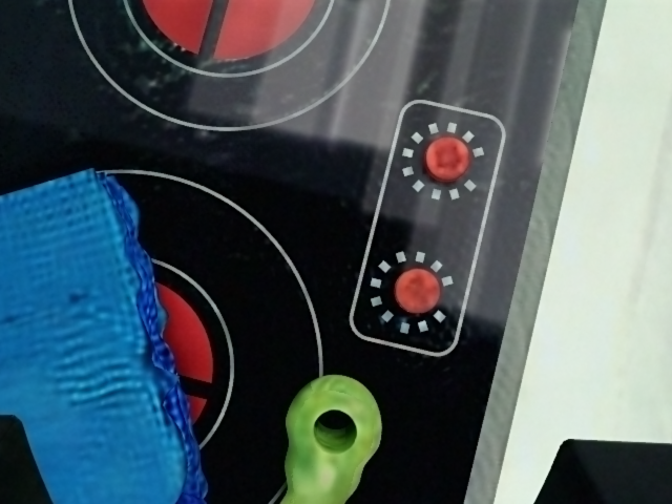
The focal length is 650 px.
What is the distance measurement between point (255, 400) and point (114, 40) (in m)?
0.11

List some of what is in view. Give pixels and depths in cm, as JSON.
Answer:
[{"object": "green handled spatula", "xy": [320, 461], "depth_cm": 15.0}]

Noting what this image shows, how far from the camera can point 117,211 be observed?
16.9cm

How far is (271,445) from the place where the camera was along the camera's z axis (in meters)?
0.17

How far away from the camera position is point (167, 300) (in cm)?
17.5

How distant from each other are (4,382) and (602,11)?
190 mm

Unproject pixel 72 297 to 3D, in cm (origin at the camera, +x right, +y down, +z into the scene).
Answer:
(-6.8, 1.2, 16.6)

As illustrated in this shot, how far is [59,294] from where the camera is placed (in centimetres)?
16.6

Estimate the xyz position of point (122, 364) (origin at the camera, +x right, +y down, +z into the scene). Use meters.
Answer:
(-0.055, 0.029, 0.165)

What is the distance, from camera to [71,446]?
163 millimetres

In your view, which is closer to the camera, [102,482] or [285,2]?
[102,482]

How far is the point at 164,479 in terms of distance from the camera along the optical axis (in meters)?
0.16

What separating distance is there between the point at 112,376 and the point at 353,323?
0.209ft

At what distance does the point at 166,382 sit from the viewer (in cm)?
16.5

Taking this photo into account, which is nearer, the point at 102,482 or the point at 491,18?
the point at 102,482

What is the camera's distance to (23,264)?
166mm

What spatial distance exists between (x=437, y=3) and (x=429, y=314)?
87mm
